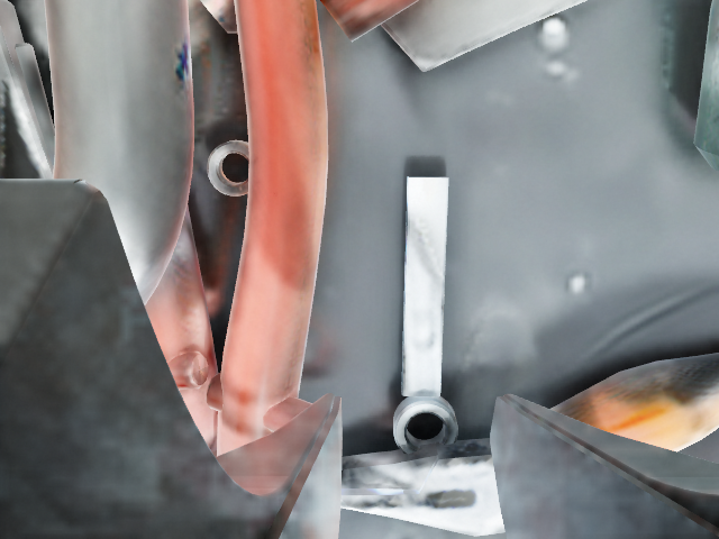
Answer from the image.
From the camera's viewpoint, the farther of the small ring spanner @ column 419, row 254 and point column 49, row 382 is the small ring spanner @ column 419, row 254.
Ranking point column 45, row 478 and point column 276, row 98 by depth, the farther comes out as point column 276, row 98.
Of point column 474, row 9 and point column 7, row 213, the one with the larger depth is point column 474, row 9.
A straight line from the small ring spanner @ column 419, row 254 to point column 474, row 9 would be 2.1 inches long.
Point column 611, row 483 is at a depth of 3.0 inches.
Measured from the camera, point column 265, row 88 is 5.6 inches away.
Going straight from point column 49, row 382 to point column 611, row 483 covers 2.7 inches.
